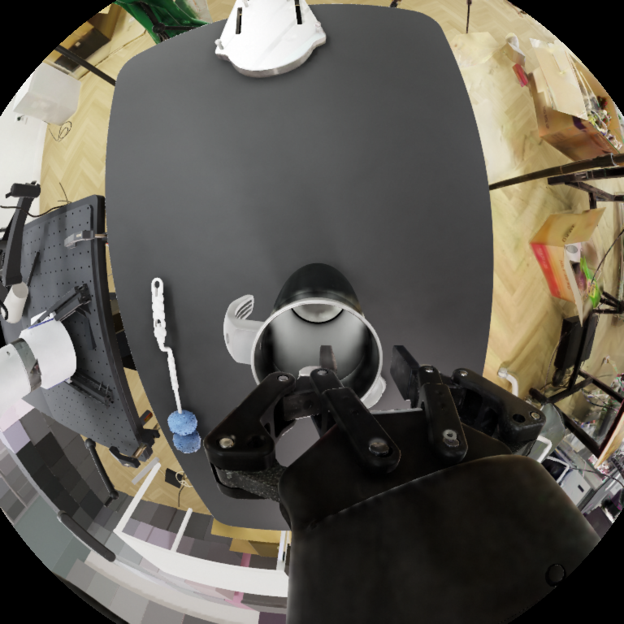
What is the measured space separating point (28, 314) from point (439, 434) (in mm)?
940

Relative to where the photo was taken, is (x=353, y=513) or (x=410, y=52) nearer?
(x=353, y=513)

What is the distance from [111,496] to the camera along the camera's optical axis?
0.38m

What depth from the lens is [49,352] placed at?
320 millimetres

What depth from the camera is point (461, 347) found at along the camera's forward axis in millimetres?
392

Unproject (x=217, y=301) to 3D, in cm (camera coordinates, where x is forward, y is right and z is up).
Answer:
(38.1, -14.9, 1.7)

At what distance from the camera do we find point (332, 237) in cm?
35.3

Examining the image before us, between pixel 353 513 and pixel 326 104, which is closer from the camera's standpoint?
pixel 353 513

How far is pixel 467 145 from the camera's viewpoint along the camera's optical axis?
0.30 metres

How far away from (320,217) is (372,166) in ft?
0.37

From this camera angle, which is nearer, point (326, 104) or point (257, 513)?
point (326, 104)

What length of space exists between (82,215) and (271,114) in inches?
16.60

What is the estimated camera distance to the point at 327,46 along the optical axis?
0.853ft

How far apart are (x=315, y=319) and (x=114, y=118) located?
57.3cm

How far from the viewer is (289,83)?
0.28m

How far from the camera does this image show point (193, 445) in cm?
40.4

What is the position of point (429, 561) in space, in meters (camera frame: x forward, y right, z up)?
(0.020, 0.016, -0.034)

